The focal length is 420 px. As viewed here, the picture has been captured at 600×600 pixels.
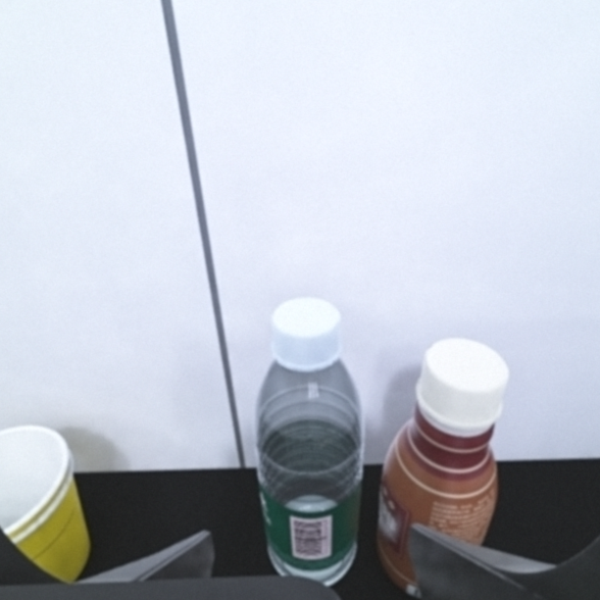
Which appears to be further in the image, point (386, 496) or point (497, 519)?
point (497, 519)

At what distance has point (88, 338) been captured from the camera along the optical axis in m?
0.266

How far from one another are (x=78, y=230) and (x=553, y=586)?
0.239 m

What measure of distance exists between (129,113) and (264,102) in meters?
0.063

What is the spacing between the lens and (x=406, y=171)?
0.209 meters

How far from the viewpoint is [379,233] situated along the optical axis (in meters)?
0.228

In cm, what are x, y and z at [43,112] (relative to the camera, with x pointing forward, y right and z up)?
(19.4, -11.8, 8.6)

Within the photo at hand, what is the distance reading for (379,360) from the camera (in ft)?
0.912

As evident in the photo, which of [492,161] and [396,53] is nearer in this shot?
[396,53]

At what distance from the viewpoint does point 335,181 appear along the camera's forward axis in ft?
0.695

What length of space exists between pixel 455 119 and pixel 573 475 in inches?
11.24

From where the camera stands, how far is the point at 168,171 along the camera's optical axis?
0.209 metres

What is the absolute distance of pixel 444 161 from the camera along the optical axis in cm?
20.7

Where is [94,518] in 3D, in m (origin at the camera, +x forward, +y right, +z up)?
(0.306, -0.147, -0.156)

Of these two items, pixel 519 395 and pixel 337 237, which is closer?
pixel 337 237

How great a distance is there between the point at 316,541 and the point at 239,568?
81 mm

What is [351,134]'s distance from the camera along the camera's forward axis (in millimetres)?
199
